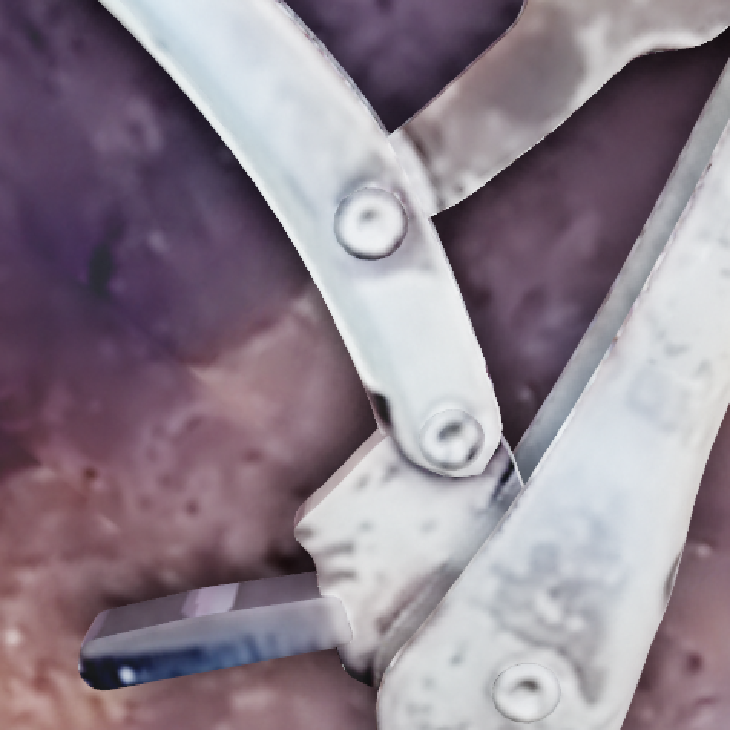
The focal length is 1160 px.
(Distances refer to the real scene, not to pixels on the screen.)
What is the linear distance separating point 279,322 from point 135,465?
0.095 ft

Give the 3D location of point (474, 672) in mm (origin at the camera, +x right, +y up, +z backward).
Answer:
(14, -40, -153)

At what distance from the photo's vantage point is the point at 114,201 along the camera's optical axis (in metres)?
0.151

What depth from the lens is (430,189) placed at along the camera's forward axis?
14.1 centimetres

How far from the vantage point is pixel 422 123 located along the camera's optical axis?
0.454 ft

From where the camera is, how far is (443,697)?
0.507 ft

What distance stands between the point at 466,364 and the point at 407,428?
1.1cm

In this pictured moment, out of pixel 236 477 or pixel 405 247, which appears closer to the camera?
pixel 405 247

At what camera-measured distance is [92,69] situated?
146 mm

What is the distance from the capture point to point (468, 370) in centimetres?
14.3

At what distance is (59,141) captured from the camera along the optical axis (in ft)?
0.489

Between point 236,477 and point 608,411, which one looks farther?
point 236,477

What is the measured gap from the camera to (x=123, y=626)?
15.8 centimetres

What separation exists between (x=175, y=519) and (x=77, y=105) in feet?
0.191

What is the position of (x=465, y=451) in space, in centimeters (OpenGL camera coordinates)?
(1.3, -1.1, -14.6)

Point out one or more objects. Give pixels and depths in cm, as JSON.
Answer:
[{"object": "open locking pliers", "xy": [517, 562], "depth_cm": 14.8}]

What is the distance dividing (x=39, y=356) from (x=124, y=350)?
0.012 meters
